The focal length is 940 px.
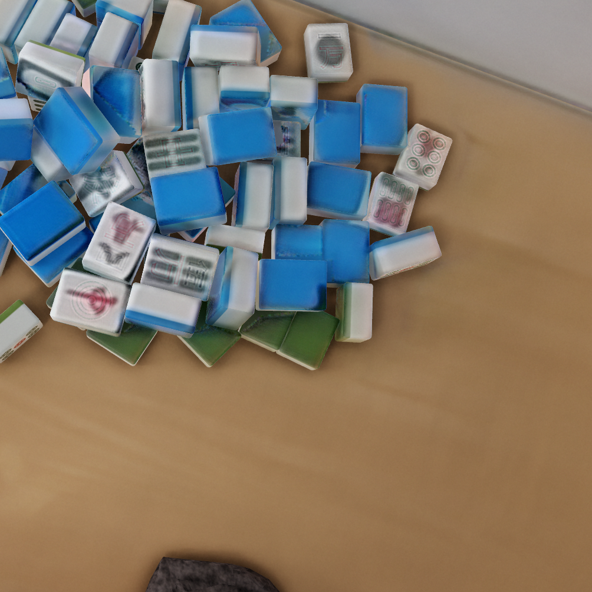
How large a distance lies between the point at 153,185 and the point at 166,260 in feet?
0.160

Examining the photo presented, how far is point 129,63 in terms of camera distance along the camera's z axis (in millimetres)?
619

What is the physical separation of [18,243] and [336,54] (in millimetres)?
249

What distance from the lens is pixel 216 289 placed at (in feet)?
1.922

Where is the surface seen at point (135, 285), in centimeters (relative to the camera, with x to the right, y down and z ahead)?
(-9.6, -0.7, 56.4)

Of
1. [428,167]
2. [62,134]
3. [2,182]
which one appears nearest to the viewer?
[62,134]

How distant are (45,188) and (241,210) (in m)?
0.122

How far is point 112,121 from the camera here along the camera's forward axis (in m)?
0.581

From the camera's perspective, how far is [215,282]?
23.30 inches

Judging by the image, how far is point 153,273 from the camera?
57.4 cm

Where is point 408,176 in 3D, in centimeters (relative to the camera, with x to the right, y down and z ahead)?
(7.7, -8.2, 64.3)

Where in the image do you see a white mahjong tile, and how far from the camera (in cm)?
[117,237], 57.2 cm

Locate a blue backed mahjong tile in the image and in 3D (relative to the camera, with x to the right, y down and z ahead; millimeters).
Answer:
(53, 228), at (-146, -41, 566)

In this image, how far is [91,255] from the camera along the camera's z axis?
22.36 inches

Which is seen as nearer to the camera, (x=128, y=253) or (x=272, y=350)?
(x=128, y=253)

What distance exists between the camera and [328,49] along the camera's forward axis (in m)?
0.641

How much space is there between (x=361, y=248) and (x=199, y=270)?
11.3cm

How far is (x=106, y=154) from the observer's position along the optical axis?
1.865 ft

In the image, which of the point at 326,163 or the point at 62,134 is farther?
the point at 326,163
